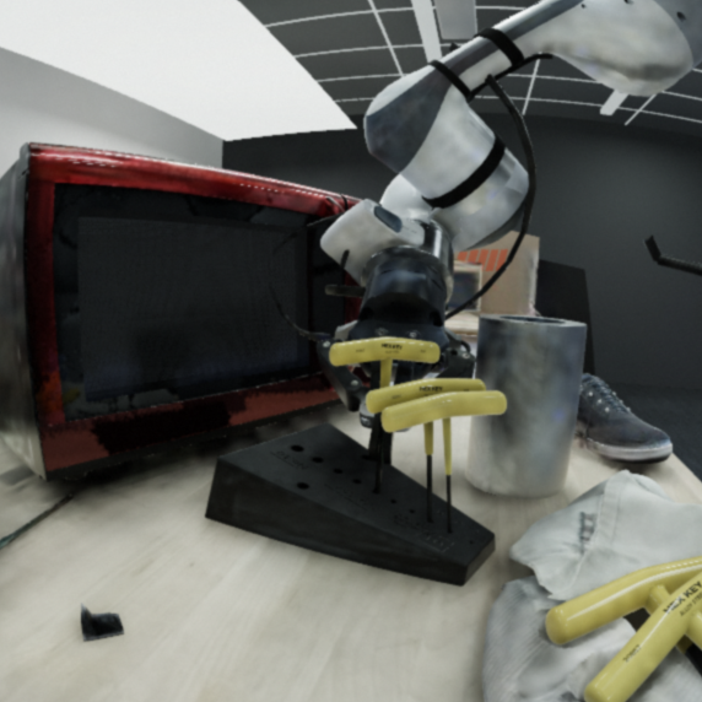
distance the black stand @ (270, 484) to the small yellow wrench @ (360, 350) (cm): 11
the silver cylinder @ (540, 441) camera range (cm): 38
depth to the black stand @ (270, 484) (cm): 33
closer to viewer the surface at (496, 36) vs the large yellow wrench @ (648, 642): large yellow wrench @ (648, 642)
